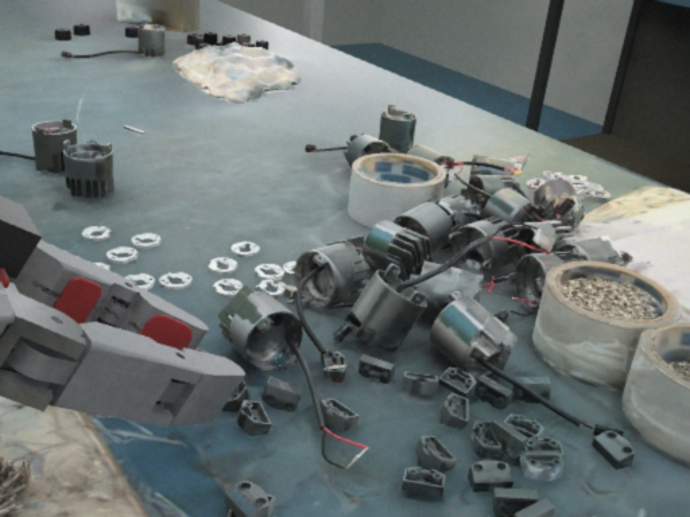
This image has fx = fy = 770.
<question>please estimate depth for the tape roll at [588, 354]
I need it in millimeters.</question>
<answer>537 millimeters</answer>
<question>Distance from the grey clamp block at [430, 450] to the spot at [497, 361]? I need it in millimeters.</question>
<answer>100 millimeters</answer>
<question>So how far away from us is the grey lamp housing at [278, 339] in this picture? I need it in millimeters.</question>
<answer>540 millimeters</answer>
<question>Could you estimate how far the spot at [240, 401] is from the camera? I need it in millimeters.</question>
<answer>484 millimeters</answer>
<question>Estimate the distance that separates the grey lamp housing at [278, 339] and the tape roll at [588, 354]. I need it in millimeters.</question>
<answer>216 millimeters</answer>
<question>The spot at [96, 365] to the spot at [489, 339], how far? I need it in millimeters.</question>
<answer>273 millimeters</answer>
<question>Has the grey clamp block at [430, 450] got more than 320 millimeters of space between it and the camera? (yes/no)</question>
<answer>yes</answer>
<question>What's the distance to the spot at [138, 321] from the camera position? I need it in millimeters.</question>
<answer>472 millimeters</answer>
